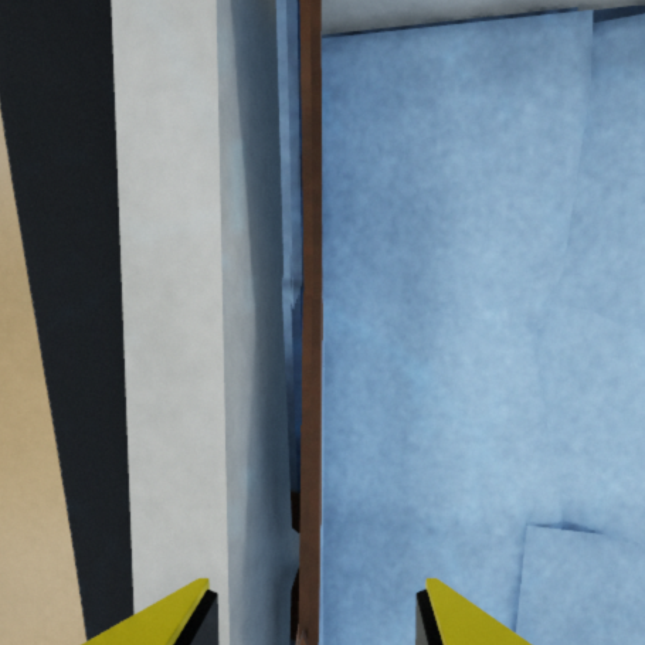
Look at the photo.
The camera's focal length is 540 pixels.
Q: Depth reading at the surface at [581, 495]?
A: 15.5 centimeters
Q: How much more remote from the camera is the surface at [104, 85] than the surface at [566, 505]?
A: 4.3 centimeters
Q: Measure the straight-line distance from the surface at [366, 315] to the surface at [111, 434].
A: 10.5 centimeters
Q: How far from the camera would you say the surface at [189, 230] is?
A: 11.4 centimeters
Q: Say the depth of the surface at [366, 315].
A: 16.7 centimeters
